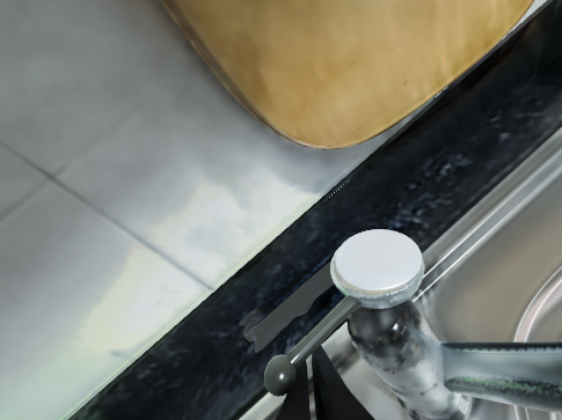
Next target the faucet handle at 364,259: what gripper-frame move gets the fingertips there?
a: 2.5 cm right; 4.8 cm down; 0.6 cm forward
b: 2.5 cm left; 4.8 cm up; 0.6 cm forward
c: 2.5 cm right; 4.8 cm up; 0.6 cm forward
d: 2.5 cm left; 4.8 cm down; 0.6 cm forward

c

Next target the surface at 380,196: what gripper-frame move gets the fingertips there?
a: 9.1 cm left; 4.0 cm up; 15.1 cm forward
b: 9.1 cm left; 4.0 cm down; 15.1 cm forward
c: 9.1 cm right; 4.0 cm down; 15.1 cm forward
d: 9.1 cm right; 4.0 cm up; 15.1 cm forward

d

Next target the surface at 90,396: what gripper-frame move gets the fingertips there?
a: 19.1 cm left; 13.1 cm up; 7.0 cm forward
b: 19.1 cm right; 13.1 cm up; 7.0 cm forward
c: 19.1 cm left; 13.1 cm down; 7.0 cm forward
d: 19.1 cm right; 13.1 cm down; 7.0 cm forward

c

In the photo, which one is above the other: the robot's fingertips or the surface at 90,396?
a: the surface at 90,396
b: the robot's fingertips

b

